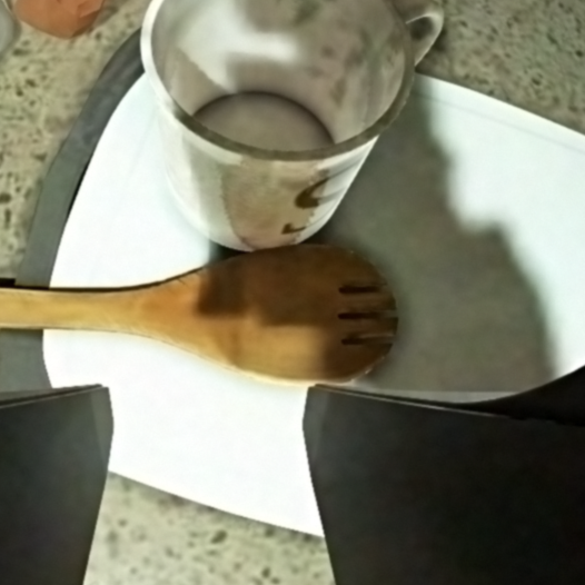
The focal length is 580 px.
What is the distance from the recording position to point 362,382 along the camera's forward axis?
255 mm

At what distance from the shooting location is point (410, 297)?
26.7cm

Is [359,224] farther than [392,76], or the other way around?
[359,224]

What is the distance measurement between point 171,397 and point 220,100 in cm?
14.4

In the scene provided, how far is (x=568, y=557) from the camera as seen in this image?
32mm

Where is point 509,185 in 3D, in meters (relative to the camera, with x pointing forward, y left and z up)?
(0.291, -0.118, 0.054)

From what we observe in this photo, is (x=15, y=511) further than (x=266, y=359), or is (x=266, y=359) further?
(x=266, y=359)

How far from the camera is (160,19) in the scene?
17.5 cm

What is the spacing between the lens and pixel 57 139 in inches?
10.54

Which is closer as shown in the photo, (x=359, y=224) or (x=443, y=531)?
(x=443, y=531)

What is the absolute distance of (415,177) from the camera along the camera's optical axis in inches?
11.13

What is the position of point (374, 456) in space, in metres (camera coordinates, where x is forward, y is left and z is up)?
(0.071, -0.011, -0.021)

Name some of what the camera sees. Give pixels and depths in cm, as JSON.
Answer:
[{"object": "white mug", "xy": [256, 141], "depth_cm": 26.9}, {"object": "wooden slotted spoon", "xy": [280, 320], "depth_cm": 25.1}]

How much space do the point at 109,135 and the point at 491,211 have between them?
0.647 feet

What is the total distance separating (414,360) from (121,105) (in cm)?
18.9

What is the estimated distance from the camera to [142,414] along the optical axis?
237mm

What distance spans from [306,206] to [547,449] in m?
0.181

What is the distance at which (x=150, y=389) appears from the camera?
240 mm
